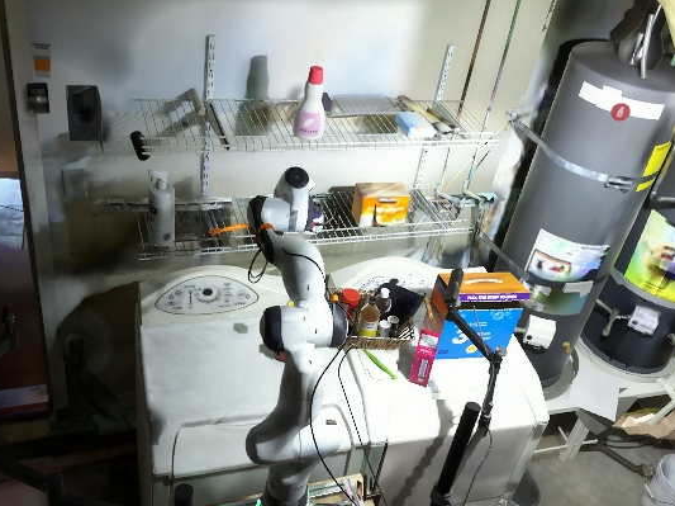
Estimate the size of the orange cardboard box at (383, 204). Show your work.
Actual size ≈ 21.0 cm
Endpoints: (352, 204), (409, 204)
Apparent size = 409 - 352 = 57 px
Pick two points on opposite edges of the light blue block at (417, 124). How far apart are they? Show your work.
Actual size ≈ 11.8 cm
Endpoints: (397, 124), (431, 124)
Apparent size = 431 - 397 = 34 px
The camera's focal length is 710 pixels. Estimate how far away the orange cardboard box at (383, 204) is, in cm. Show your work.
Depth = focal length × actual size / apparent size = 710 × 21.0 / 57 = 261.6 cm
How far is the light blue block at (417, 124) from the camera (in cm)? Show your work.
Depth = focal length × actual size / apparent size = 710 × 11.8 / 34 = 246.4 cm
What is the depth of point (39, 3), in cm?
202.5
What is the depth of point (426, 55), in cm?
258.1
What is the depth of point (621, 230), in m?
2.75
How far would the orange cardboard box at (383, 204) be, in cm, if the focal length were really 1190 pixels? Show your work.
Depth = focal length × actual size / apparent size = 1190 × 21.0 / 57 = 438.4 cm
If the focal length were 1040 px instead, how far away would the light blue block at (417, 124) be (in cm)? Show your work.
Depth = focal length × actual size / apparent size = 1040 × 11.8 / 34 = 360.9 cm
